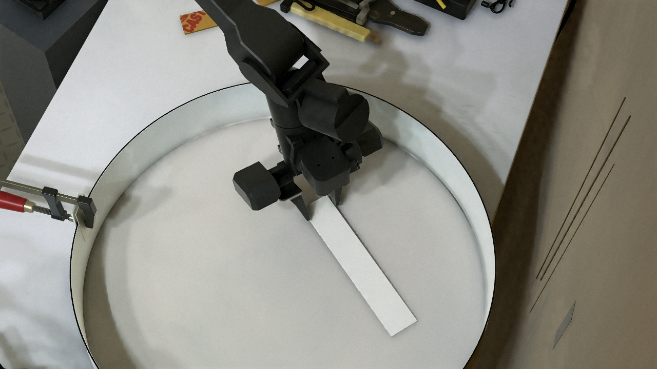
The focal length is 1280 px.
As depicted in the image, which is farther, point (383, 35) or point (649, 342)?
point (383, 35)

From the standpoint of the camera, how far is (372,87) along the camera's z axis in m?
1.75

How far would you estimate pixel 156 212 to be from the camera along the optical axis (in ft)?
5.41

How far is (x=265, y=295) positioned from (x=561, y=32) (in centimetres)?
84.3

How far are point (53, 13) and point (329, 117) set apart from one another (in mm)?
558

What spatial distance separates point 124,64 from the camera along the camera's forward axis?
1768 millimetres

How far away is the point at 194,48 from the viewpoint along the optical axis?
178.1cm

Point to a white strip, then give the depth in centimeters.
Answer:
(323, 216), 163.8 centimeters

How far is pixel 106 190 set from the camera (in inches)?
63.40

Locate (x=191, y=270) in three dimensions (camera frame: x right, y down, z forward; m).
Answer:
(-0.171, 0.108, 1.606)

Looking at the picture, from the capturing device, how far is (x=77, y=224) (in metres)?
1.54

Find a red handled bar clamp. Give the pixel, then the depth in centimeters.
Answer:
[84,202], 151.1 centimeters

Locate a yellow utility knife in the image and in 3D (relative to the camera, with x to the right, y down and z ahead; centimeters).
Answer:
[328, 19], at (0.0, -23.0, 179.0)

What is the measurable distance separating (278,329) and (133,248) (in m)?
0.22

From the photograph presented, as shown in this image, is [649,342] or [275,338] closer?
[649,342]

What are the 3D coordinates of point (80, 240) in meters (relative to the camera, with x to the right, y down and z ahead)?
(-0.302, 0.068, 1.561)

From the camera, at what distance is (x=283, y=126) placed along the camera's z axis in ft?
5.00

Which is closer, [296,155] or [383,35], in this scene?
[296,155]

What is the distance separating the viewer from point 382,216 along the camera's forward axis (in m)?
1.65

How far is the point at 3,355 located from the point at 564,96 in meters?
0.84
